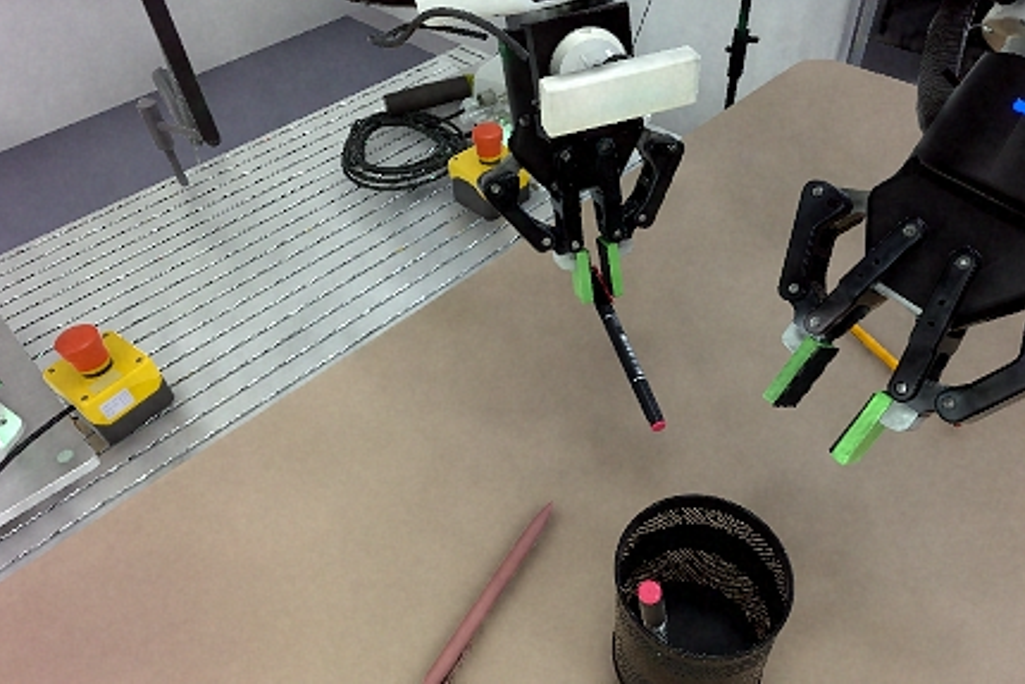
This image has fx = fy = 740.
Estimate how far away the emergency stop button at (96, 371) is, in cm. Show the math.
Physical size ≈ 11.2 cm
Edge pixels: (59, 334), (147, 421)
Size in pixels = sqrt((147 - 59)^2 + (421 - 334)^2) = 124 px
Distance from the camera = focal length * physical size / size in pixels = 740 * 11.2 / 124 = 66.8 cm
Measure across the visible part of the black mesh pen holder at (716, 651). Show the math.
Physical size ≈ 8.2 cm
Edge pixels: (615, 588), (793, 588)
Size in pixels = 793 - 615 = 178 px
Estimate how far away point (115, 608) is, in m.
0.451
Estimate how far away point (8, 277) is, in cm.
89.5
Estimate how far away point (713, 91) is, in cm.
223.9
